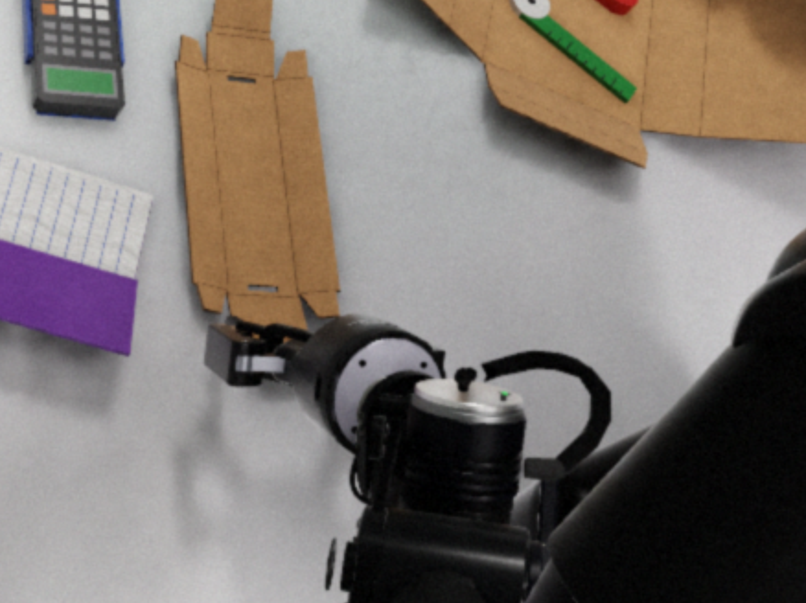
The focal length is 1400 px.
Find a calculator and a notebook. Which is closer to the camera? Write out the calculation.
Calculator: at (67, 34), depth ≈ 102.1 cm
Notebook: at (10, 269), depth ≈ 90.6 cm
Depths: 90.6 < 102.1
Closer: notebook
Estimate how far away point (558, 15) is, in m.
1.241
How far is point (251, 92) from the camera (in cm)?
107.6
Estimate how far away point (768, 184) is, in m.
1.242
